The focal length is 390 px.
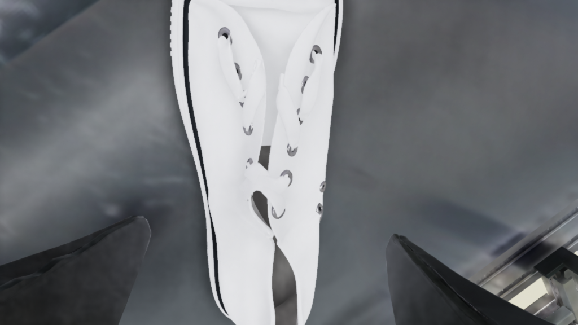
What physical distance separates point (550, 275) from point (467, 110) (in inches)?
7.55

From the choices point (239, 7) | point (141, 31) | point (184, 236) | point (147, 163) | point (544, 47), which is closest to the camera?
point (239, 7)

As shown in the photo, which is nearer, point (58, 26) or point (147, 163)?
point (58, 26)

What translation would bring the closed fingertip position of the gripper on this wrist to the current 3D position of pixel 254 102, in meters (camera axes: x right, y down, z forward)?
(-0.010, -0.050, 0.052)

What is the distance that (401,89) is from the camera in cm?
26.3

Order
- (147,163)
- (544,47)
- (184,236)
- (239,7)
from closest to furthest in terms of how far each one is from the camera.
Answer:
(239,7) < (147,163) < (184,236) < (544,47)

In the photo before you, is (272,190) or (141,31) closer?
(272,190)

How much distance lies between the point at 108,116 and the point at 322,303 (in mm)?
207

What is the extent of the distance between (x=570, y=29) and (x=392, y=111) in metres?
0.147

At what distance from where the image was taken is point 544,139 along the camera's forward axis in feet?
1.015

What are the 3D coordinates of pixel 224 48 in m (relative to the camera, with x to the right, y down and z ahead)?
(-0.031, -0.055, 0.186)

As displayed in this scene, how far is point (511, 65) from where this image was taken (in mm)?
279

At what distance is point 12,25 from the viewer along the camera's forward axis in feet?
0.646

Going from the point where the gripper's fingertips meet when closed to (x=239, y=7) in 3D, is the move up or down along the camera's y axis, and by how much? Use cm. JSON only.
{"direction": "up", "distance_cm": 9.5}

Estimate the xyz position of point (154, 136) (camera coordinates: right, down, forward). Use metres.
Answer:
(-0.080, -0.015, 0.233)

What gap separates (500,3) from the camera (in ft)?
0.856

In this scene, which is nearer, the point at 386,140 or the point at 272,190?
the point at 272,190

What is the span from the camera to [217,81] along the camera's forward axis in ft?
0.644

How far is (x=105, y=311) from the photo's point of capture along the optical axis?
117 millimetres

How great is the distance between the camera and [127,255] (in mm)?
129

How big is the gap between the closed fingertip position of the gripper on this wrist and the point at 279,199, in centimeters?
5.4

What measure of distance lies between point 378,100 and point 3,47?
0.216 meters

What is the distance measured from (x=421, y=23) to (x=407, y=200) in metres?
0.127

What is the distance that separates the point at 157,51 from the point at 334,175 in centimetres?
13.9

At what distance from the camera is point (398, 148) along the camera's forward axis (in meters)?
0.278

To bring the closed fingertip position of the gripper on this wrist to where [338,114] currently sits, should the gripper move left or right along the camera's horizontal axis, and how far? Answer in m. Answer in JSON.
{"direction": "right", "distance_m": 0.040}

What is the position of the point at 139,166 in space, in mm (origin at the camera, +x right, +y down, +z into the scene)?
(-91, 2, 236)
